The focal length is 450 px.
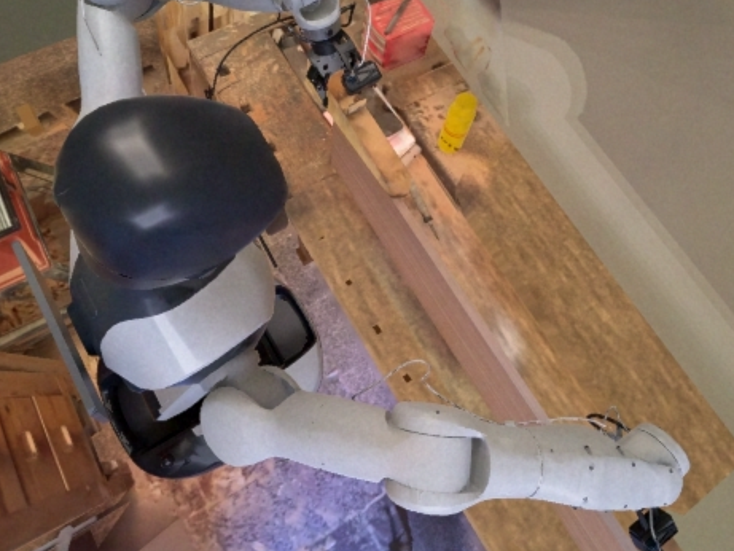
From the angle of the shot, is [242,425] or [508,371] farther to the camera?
[508,371]

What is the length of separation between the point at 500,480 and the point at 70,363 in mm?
565

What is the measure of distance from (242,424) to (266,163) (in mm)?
372

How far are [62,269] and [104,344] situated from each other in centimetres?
95.4

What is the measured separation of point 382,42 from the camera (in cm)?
117.9

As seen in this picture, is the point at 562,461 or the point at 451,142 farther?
the point at 451,142

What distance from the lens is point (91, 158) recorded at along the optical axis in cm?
35.8

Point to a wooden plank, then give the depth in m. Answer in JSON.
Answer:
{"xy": [382, 212], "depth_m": 1.030}

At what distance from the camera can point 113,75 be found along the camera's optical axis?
0.699 meters

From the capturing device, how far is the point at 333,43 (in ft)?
2.539

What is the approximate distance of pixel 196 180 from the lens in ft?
1.255

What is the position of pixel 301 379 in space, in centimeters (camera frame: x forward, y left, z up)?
(158.7, 22.7, -35.8)

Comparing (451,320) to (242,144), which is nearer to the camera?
(242,144)

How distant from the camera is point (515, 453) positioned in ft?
1.780

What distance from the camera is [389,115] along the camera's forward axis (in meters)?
1.276

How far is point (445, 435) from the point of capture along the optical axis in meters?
0.523

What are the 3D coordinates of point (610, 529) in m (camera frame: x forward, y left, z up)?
(0.825, -0.431, -0.447)

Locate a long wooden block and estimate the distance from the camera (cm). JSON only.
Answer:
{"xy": [354, 115], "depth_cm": 89.6}

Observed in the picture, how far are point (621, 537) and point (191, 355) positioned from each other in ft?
2.611
